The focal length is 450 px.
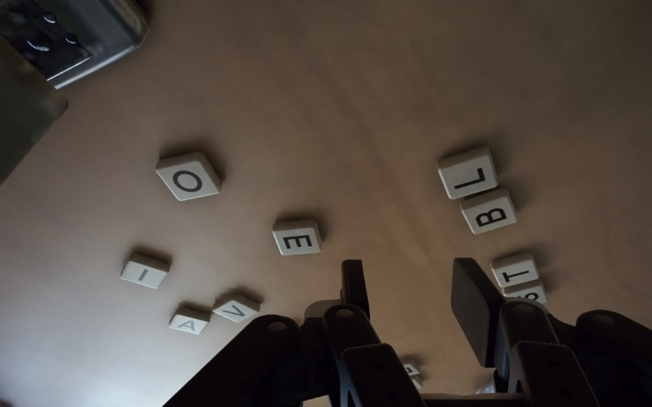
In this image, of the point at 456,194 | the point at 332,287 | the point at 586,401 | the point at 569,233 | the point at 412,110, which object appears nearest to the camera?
the point at 586,401

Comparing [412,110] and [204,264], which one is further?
[204,264]

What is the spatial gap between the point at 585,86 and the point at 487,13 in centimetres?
4.4

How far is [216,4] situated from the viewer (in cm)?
12.5

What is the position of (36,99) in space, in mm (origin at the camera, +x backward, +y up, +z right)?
(-97, 22, -62)

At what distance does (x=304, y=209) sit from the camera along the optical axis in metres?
0.187

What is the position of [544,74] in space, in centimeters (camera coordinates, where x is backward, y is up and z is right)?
(-14.0, 4.0, 6.8)

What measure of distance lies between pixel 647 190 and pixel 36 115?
0.674ft

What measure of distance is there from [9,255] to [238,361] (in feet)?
0.553

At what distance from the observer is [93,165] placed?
0.557ft

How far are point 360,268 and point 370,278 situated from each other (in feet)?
0.232

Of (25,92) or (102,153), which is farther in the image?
(102,153)

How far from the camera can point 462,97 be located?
5.77 inches

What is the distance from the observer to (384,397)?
0.282 ft

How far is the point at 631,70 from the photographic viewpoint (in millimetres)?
139

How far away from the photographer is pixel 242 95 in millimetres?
146

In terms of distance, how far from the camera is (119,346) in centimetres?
28.4
